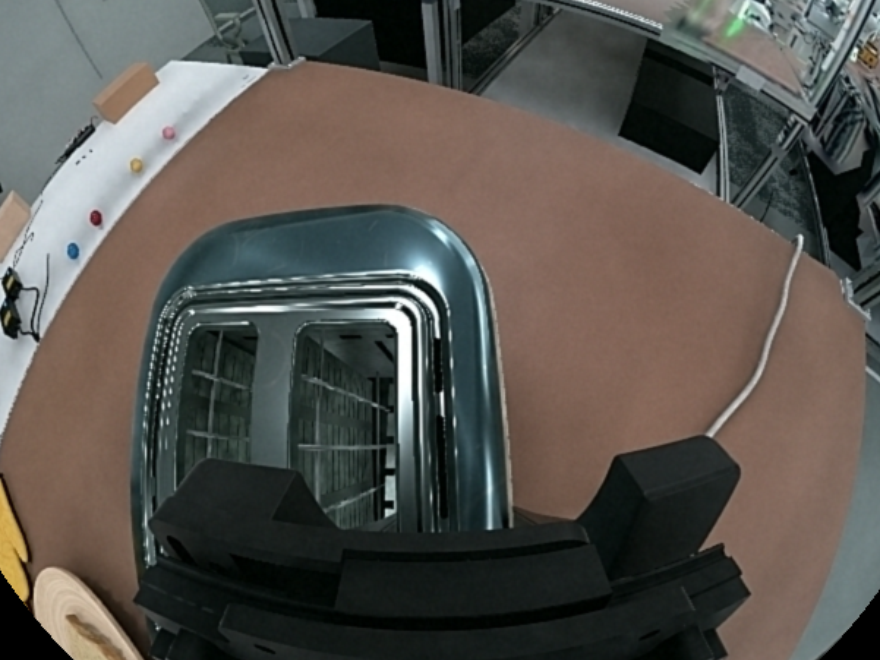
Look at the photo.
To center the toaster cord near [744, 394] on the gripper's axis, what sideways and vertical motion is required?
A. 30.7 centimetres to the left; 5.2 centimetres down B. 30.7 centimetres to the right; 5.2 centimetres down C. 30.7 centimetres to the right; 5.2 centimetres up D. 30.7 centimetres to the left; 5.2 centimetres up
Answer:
B. 30.7 centimetres to the right; 5.2 centimetres down
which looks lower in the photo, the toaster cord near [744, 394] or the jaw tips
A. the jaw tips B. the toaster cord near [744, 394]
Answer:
A. the jaw tips
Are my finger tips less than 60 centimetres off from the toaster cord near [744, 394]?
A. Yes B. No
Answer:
A. Yes
